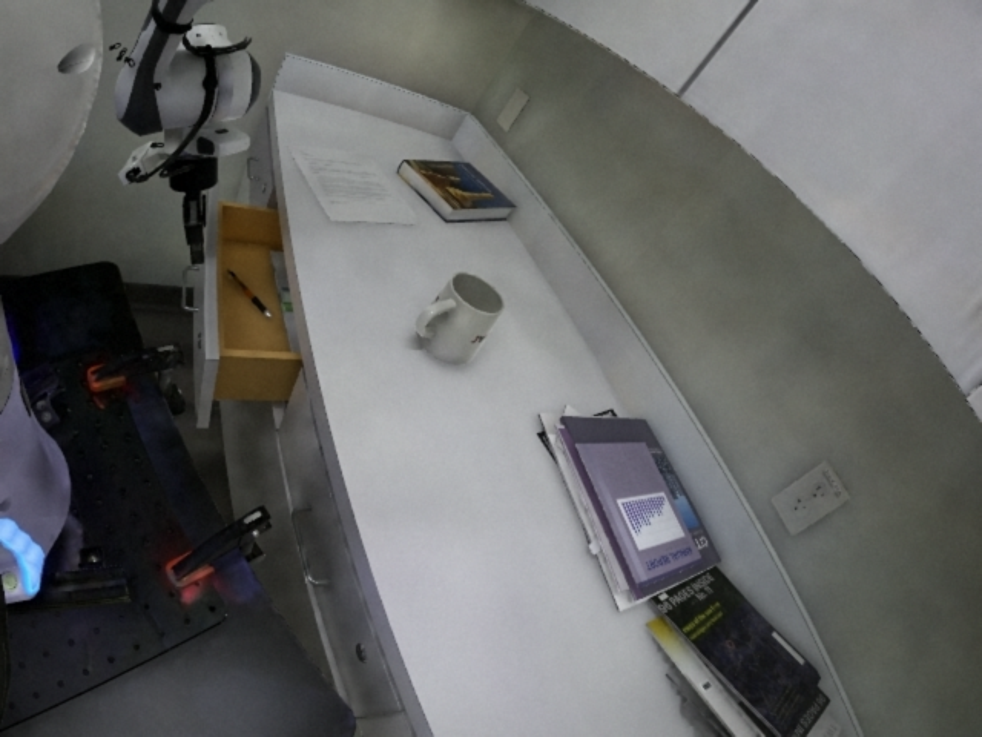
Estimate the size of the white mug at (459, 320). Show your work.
True size ≈ 13.7 cm
Edge pixels: (431, 354), (489, 284)
Size in the image = √((489 − 431)² + (354 − 284)²) = 91 px
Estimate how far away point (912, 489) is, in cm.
51.3
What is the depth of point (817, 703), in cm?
50.0
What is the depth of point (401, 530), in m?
0.504
